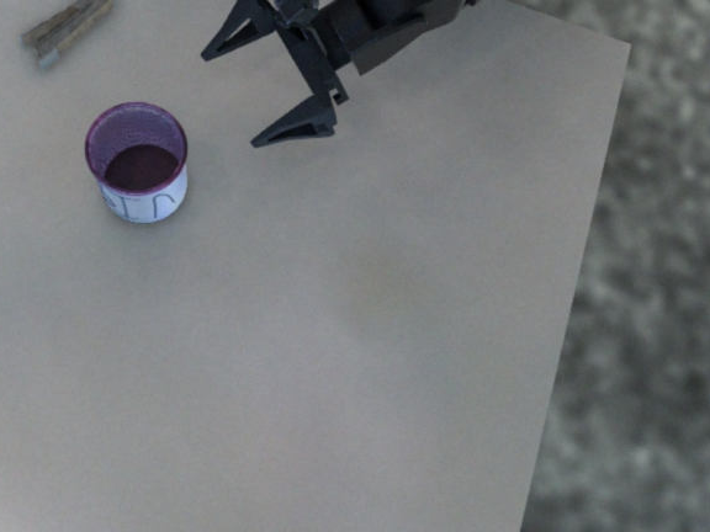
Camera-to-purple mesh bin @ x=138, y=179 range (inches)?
39.5 inches

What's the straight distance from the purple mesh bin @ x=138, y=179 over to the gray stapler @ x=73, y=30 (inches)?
6.7 inches

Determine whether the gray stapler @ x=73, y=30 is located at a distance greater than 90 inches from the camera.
no

